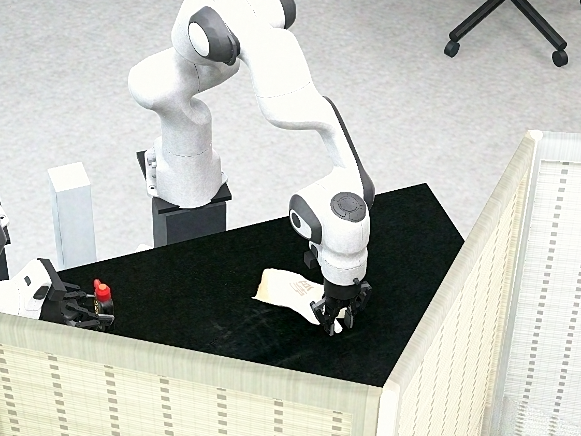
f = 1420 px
How far is the point at column 553, row 192 from me, looking through this camera? Give it in m. Roughly is fine. Just the number.
2.0
Tell me how far into the scene the point at column 407, row 293 sits, measured from the camera. Give it in m. Roughly is fine. Just the number.
3.0
Between the point at column 292, row 53 and the point at column 220, row 231, what's closest to the camera?
point at column 292, row 53
